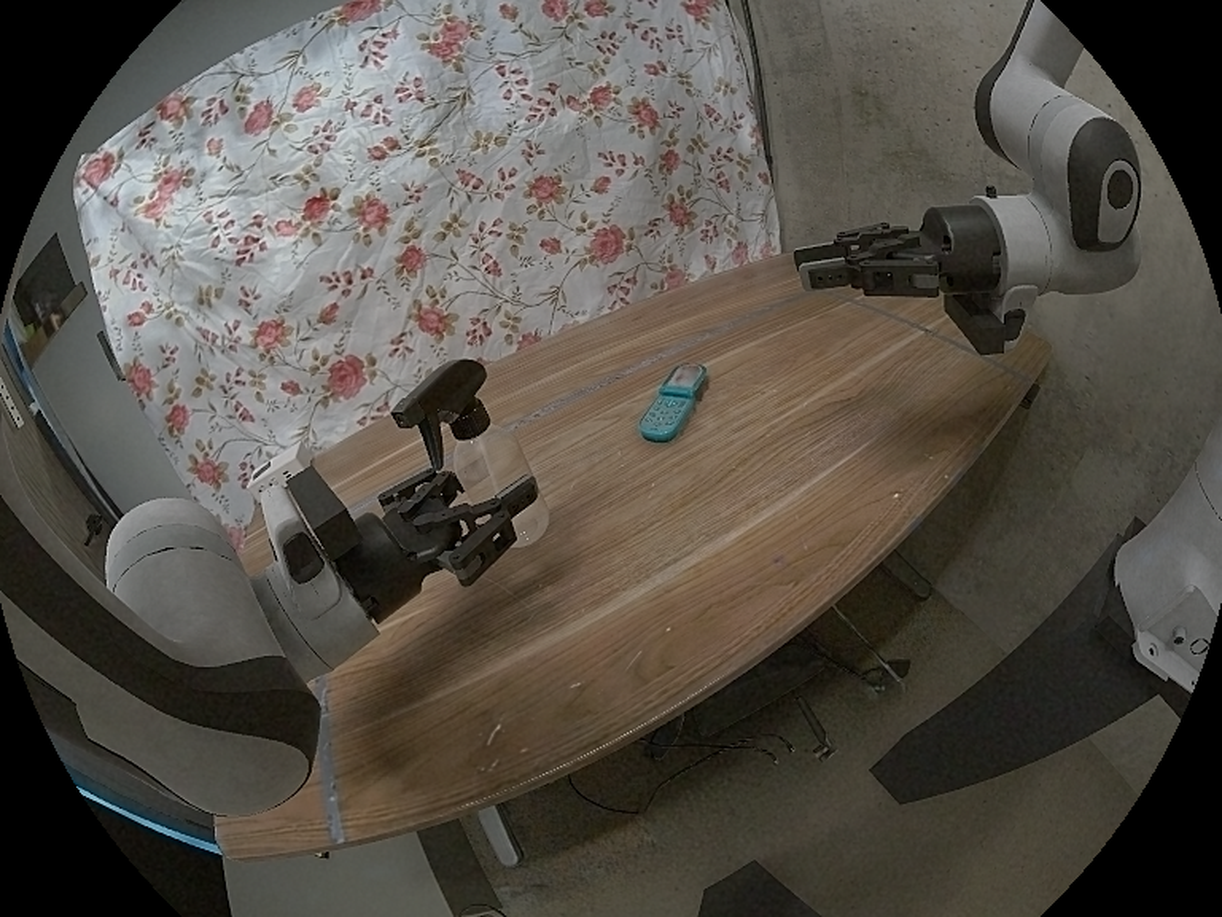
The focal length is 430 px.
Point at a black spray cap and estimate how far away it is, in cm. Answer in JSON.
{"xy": [460, 389], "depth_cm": 30.1}
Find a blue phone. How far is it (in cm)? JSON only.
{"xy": [678, 390], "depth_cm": 56.9}
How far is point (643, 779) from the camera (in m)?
0.902
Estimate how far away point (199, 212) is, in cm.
43.0
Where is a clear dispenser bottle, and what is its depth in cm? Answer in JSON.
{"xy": [503, 467], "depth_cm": 32.9}
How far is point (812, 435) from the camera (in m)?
0.485
